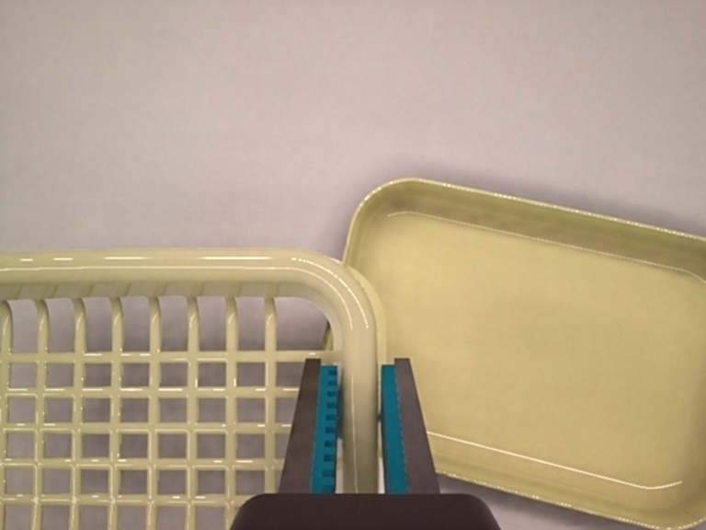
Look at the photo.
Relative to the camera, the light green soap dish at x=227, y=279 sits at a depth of 0.154 meters.
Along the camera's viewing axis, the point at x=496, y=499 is 0.211 meters out.
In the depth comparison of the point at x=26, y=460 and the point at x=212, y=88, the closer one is the point at x=26, y=460.
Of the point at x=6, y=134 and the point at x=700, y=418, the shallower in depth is the point at x=700, y=418.
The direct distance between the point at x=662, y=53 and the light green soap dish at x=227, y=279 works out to 0.164 meters.
